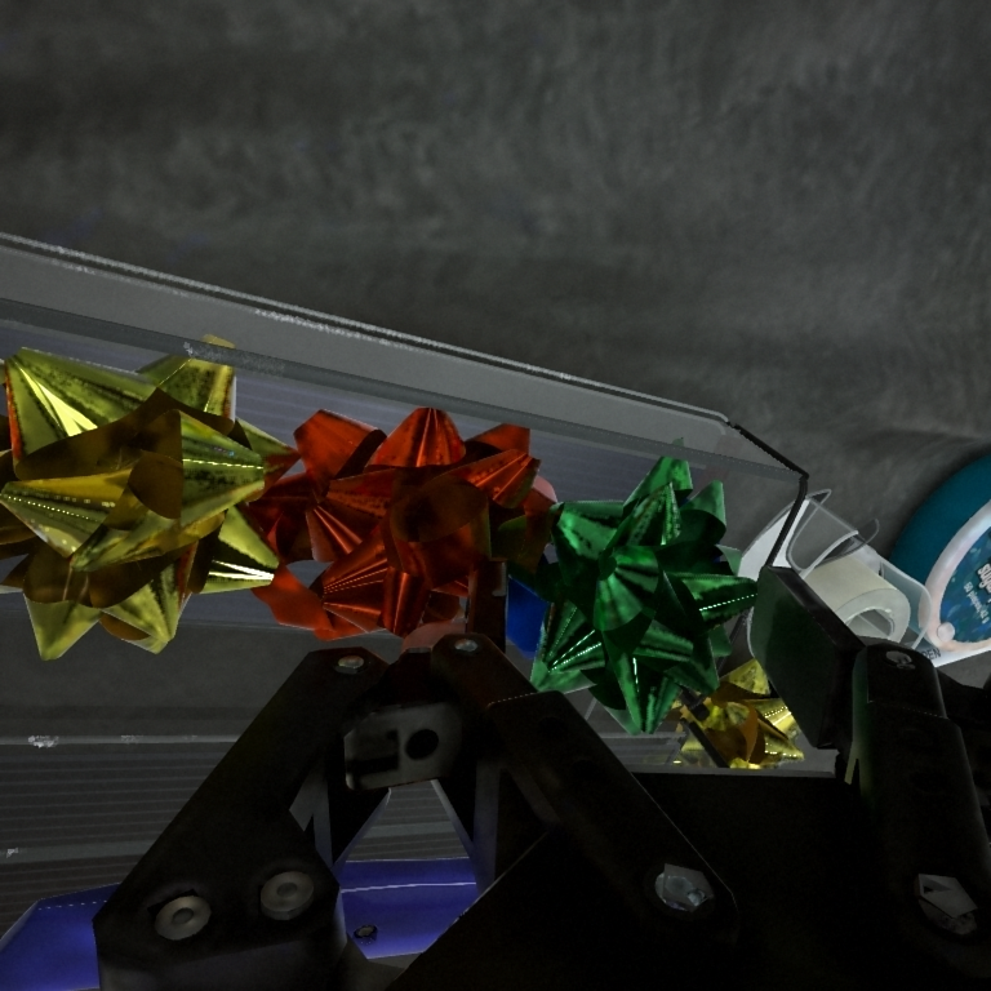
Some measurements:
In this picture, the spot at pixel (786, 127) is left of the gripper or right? My answer: right.
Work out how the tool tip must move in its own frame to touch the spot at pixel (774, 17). Go 2.7cm right, 12.4cm up and 2.0cm forward.
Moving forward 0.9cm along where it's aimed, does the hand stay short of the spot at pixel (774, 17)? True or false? True
